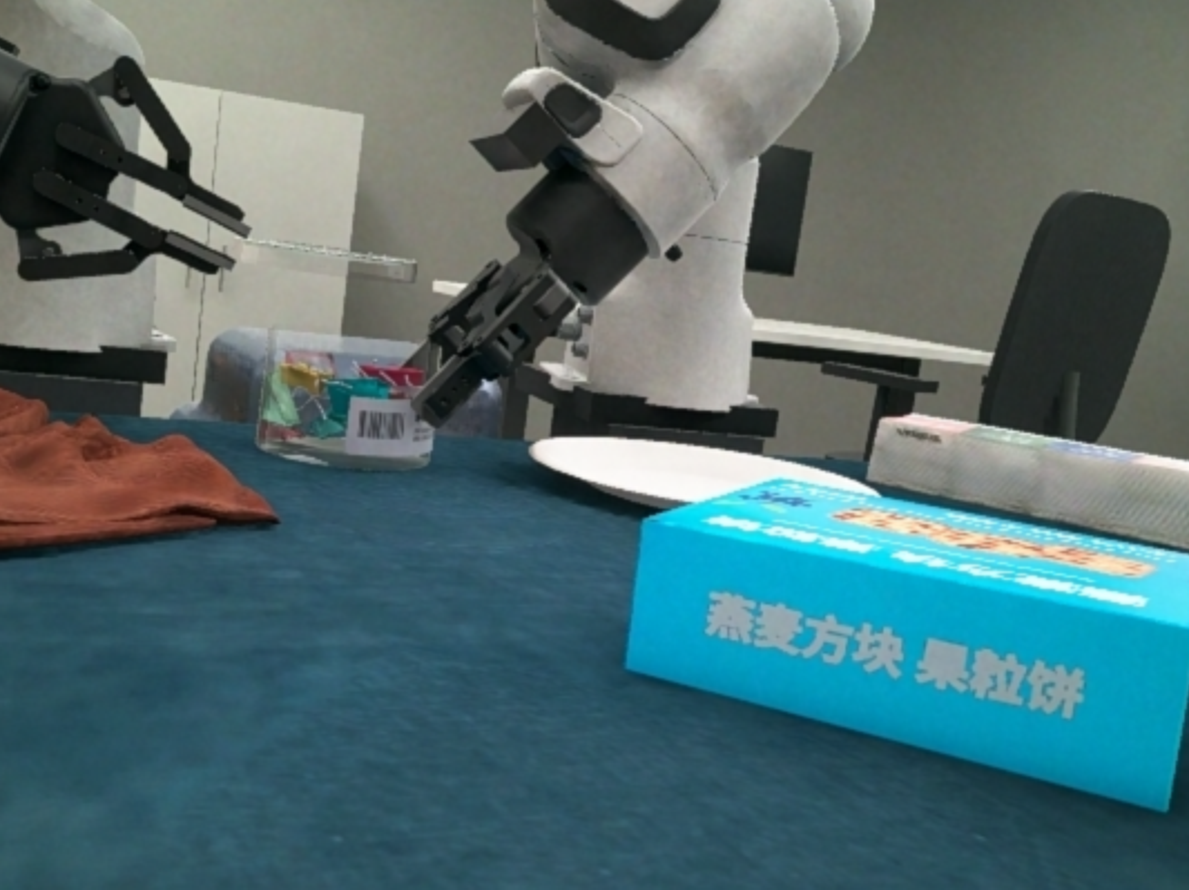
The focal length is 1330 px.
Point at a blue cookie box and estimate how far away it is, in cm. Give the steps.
Location: (978, 661)
Edge pixels: (634, 581), (1188, 685)
Span in the image = √((1188 − 634)² + (685 − 581)²) = 564 px
Real span ≈ 16.0 cm
Distance = focal length × real span ÷ span in the image = 1330 × 16.0 ÷ 564 = 37.7 cm
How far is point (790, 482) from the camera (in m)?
0.529
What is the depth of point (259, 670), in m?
0.381
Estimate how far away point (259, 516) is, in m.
0.548
